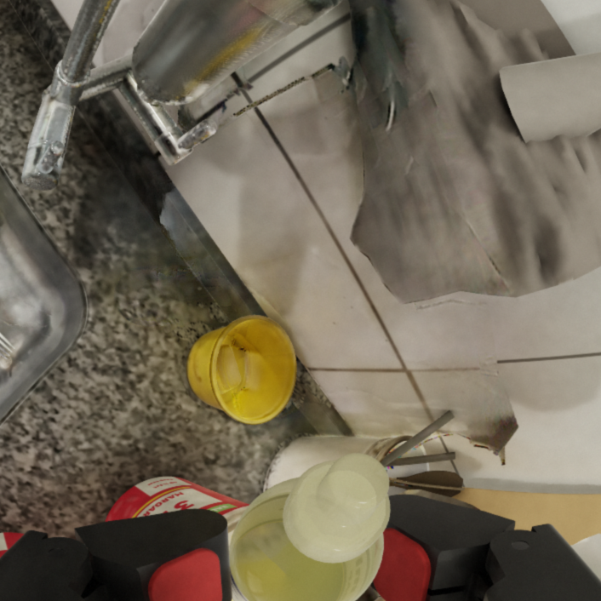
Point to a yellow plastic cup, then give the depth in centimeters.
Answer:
(266, 397), 46.7 centimeters

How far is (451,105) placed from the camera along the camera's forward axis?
0.626 feet

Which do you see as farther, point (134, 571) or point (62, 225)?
point (62, 225)

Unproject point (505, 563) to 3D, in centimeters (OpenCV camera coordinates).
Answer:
(6.3, 8.0, 8.9)

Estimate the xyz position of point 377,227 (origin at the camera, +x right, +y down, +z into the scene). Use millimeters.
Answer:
(45, -42, 221)

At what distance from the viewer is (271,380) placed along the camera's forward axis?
0.48 meters

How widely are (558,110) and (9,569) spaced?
0.28m

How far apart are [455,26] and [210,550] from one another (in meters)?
0.28

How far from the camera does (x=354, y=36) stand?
0.19m

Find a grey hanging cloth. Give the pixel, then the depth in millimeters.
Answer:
(477, 102), 180 millimeters

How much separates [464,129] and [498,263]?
7.8cm

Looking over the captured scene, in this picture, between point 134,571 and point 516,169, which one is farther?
point 516,169

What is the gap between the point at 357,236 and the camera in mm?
229

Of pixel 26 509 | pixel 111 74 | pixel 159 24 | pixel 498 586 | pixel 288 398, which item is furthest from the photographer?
pixel 288 398

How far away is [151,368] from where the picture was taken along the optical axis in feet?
1.36

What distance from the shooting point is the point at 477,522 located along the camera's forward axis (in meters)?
0.12

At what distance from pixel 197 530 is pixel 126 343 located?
31.5 centimetres

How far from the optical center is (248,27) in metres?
0.14

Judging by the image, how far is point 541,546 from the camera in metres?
0.09
